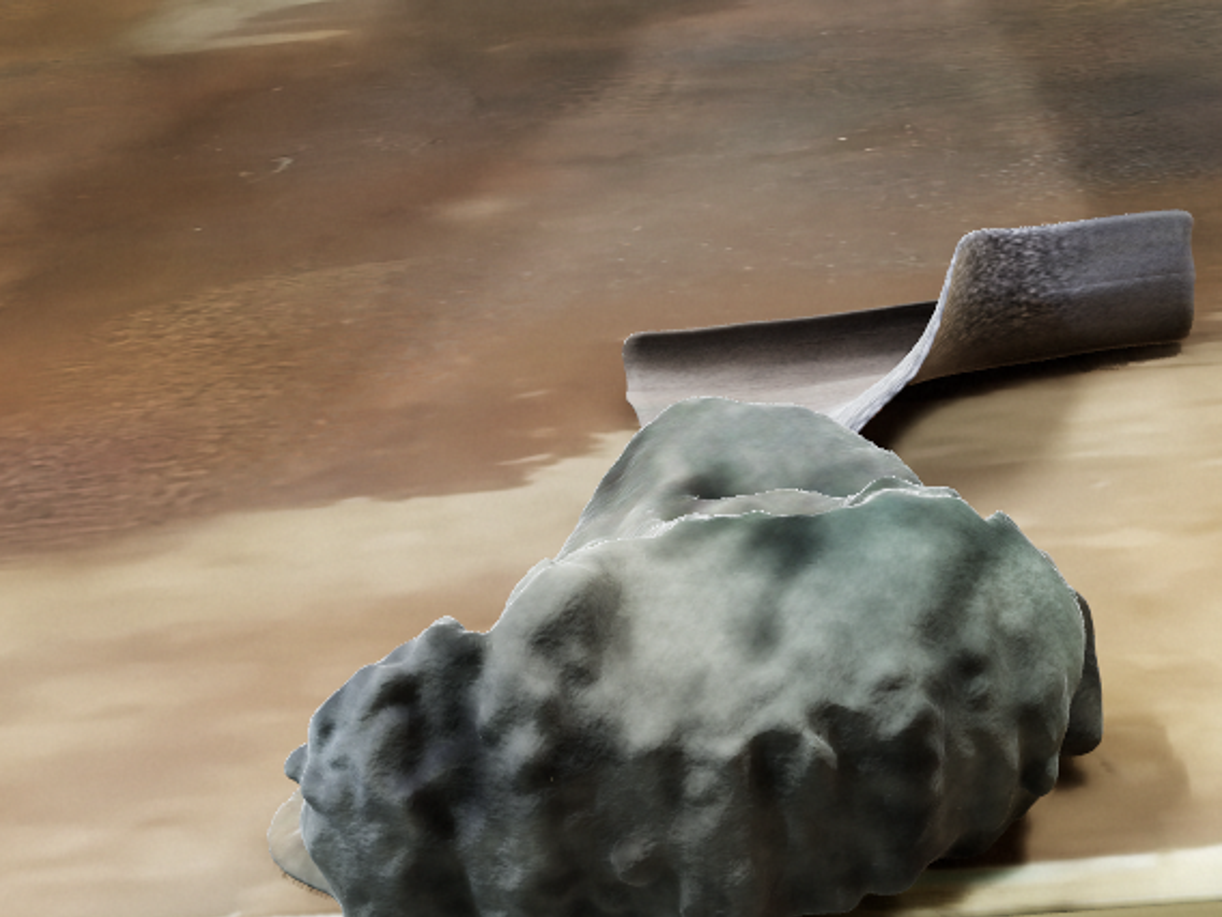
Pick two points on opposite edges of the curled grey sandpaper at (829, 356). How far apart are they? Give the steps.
True size ≈ 12.6 cm
Opposite edges: (634, 413), (1191, 253)
Size in pixels = sqrt((1191 - 634)^2 + (413 - 253)^2) = 580 px
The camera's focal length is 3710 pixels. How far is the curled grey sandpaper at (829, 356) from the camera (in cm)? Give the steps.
Depth = focal length * true size / size in pixels = 3710 * 12.6 / 580 = 80.6 cm
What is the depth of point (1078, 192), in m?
0.926
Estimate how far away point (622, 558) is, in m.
0.594
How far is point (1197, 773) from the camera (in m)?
0.635
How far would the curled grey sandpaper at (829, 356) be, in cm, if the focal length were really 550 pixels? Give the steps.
Depth = focal length * true size / size in pixels = 550 * 12.6 / 580 = 11.9 cm
